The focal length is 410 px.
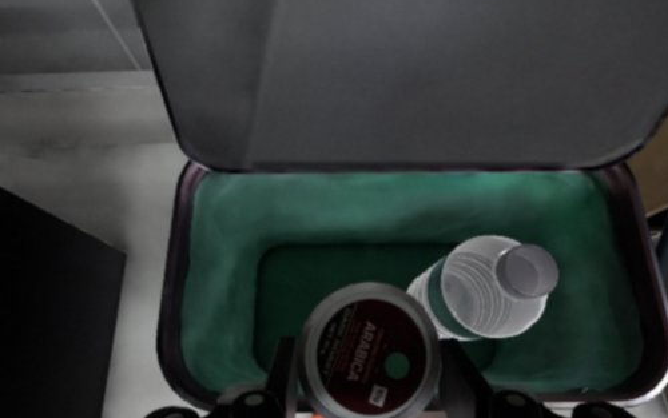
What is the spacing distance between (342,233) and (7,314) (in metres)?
0.25

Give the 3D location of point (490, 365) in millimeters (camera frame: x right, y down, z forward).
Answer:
(143, 142, 378)

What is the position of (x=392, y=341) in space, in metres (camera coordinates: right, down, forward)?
(0.021, 0.047, 0.147)

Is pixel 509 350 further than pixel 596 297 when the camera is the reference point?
Yes

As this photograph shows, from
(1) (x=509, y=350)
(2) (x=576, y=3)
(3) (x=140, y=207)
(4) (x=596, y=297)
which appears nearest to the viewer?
(2) (x=576, y=3)

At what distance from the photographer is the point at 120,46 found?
0.34 metres

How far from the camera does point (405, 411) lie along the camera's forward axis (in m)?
0.14

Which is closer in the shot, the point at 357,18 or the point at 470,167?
the point at 357,18

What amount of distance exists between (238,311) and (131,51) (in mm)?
234

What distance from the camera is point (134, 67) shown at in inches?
14.37

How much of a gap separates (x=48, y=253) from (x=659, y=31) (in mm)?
374

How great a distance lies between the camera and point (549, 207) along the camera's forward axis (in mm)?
285

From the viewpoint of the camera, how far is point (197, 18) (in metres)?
0.16

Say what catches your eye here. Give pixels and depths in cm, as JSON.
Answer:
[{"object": "coffee pod", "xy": [348, 342], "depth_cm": 14.7}]

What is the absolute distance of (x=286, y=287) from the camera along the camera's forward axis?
40.4cm

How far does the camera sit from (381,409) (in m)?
0.14

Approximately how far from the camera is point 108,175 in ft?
1.46

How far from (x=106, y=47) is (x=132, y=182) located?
0.15 metres
